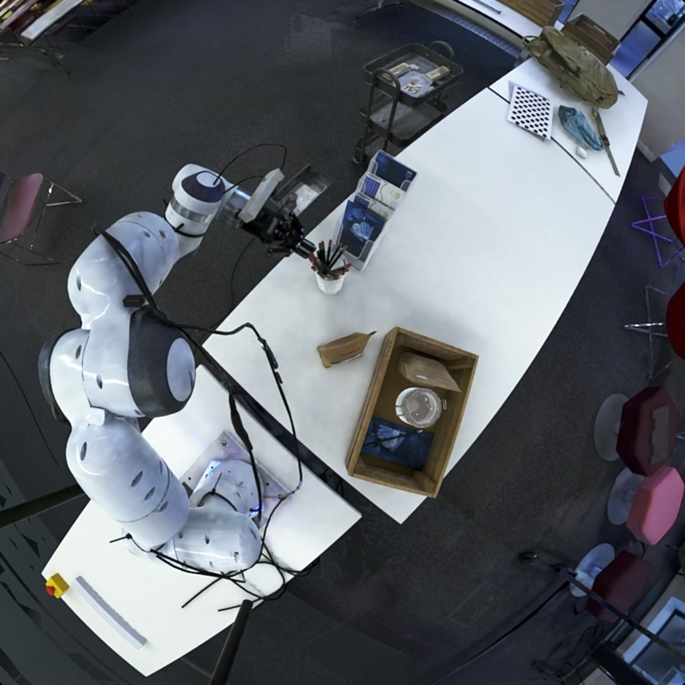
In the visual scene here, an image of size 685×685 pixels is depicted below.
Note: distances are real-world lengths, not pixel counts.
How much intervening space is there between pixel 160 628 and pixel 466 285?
152.0 centimetres

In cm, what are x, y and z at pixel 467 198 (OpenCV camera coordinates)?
(40.4, -46.5, 95.2)

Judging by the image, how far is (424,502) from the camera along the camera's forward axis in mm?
1534

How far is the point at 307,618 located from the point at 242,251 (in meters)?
2.079

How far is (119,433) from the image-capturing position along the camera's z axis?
0.936 ft

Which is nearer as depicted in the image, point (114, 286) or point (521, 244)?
point (114, 286)

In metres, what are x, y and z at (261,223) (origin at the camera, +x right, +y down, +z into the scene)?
(-0.171, -0.253, 0.660)

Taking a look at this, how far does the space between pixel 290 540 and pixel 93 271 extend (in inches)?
31.82

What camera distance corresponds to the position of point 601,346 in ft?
5.513

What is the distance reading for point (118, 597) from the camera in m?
0.718

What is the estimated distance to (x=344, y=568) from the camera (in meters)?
1.472

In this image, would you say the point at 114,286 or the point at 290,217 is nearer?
the point at 114,286

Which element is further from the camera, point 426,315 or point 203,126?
point 203,126

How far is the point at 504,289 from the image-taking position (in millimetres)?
919

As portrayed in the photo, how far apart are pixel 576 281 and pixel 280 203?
1541 mm

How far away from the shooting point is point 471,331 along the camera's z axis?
2.945ft

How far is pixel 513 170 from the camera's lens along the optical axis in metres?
0.979
